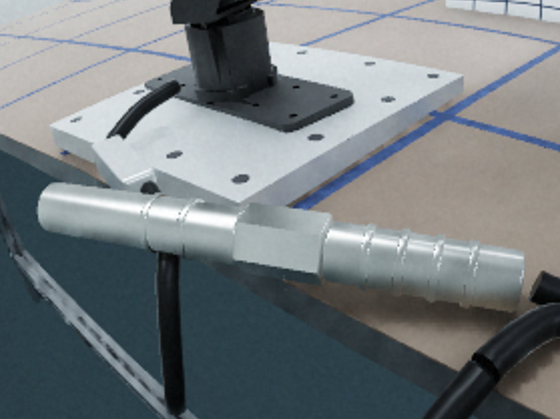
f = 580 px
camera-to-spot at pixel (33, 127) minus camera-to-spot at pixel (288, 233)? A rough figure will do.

Roughly 31 centimetres farther from the camera.

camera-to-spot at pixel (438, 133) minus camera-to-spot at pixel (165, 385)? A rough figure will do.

Roughly 11 centimetres farther from the camera.

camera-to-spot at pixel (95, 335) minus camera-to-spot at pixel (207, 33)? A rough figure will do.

Roughly 75 centimetres farther from the camera.

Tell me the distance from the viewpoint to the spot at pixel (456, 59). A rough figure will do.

The camera is 53 centimetres from the spot at pixel (456, 59).

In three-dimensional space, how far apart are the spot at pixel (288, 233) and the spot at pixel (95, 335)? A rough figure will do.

Best guess: 102 centimetres.

